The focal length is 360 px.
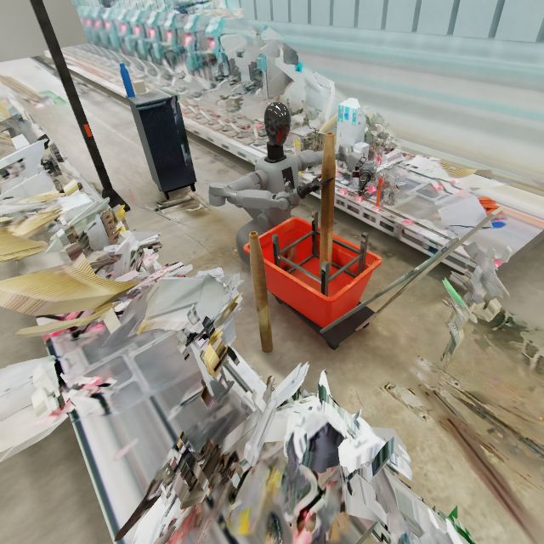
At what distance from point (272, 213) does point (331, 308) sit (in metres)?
0.859

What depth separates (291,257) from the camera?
8.121ft

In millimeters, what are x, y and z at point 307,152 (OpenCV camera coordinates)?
(231, -781, 2366)

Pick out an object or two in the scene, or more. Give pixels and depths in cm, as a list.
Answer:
- dark platform trolley (345, 325): 212.2 cm

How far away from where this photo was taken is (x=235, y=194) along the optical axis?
1.916 meters

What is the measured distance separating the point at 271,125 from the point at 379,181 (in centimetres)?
96.0

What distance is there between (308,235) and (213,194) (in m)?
0.628

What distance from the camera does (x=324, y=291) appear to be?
6.163 ft

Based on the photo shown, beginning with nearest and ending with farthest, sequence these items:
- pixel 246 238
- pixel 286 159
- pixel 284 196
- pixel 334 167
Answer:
pixel 334 167 < pixel 284 196 < pixel 286 159 < pixel 246 238

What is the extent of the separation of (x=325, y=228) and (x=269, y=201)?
12.96 inches

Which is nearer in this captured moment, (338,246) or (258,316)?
(258,316)

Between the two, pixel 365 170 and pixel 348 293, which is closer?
pixel 348 293

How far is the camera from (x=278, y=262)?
82.11 inches

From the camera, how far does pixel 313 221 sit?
2172 millimetres

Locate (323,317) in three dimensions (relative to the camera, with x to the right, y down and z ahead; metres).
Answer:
(0.285, 0.252, 2.005)

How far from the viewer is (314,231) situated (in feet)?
7.242

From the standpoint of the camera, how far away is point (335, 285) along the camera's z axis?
212.4 centimetres

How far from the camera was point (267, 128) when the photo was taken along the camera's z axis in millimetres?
2101
